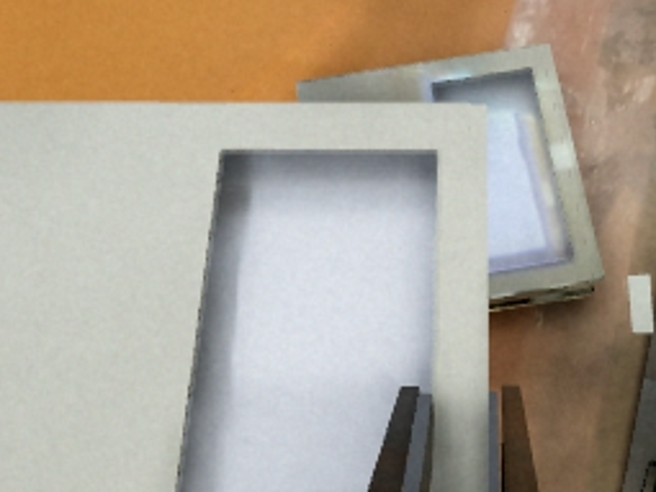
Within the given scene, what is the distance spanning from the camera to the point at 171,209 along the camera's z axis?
0.524ft

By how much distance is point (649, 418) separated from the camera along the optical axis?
1.058m

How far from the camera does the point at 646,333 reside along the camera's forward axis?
0.902 ft

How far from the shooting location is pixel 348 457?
0.144 m

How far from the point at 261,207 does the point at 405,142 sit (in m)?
0.043

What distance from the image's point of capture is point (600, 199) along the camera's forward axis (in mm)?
300

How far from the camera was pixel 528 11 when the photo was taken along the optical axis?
34.3cm

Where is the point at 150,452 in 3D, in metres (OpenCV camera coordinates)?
(-0.035, 0.044, 0.143)

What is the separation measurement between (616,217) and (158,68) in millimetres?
275

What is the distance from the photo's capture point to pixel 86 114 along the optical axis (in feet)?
0.569

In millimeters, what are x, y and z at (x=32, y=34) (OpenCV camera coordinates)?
(-163, -123, 416)

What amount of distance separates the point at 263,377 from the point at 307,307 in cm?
1.9

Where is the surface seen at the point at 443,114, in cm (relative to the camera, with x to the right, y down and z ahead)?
(3.0, -3.3, 15.0)

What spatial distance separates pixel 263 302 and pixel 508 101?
0.685 feet

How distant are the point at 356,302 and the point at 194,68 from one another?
269 mm

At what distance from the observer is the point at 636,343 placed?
0.902 feet

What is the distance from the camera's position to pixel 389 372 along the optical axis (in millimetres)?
148
